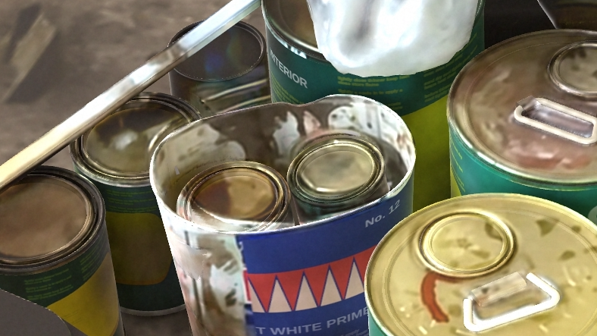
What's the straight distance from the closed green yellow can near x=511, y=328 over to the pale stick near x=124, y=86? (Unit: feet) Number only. 1.3
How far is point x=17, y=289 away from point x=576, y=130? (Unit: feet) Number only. 1.3
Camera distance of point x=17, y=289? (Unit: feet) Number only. 5.9
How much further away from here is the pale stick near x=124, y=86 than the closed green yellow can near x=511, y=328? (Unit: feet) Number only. 0.8
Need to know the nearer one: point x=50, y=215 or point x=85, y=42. point x=50, y=215
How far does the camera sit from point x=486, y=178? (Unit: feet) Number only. 5.8
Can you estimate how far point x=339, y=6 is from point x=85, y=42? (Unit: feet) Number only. 1.7
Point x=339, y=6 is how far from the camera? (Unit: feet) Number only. 5.7
